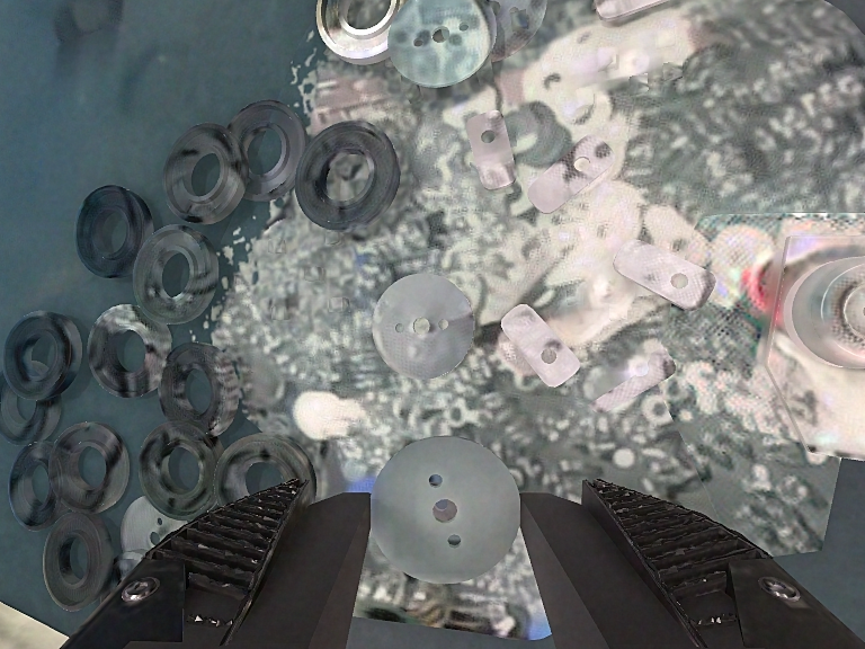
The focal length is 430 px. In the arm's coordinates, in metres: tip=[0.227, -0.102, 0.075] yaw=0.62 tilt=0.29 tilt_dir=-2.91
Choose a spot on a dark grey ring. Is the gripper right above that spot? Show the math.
Dark grey ring: at (368, 134)
Where the gripper would land: (469, 460)
Error right in the image ≈ -0.041 m
Error up in the image ≈ 0.135 m
Image right, in the arm's axes = (cos(yaw), sin(yaw)) = (cos(0.62), sin(0.62)) = (0.814, 0.581)
Image up, in the arm's axes = (-sin(yaw), cos(yaw)) = (-0.581, 0.814)
Move = error right × image right + error up × image up = -0.041 × (0.814, 0.581) + 0.135 × (-0.581, 0.814) = (-0.112, 0.086) m
New position = tip + move = (0.227, -0.102) + (-0.112, 0.086) = (0.115, -0.016) m
Length of the move = √((-0.112)² + 0.086²) = 0.141 m
Lined up (within 0.02 m)? 0.141 ≥ 0.02, so no
